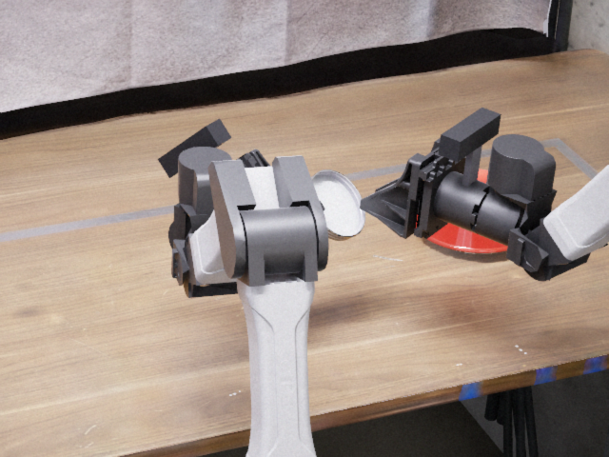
Of the surface at 320,58 and the surface at 488,188, the shallower in depth is the surface at 488,188.
Seen from the camera, the surface at 595,359 lies at a depth of 8.1 ft.
The estimated depth of the surface at 62,433 from the camera is 7.4 ft.
Straight-line distance, the surface at 488,188 to the surface at 62,433: 1.8 ft.
Comparing how far the surface at 87,433 and the surface at 37,193 are from the camera, the nearer is the surface at 87,433.
The real-world distance between the surface at 595,359 and the surface at 423,441 is approximately 4.3 ft.
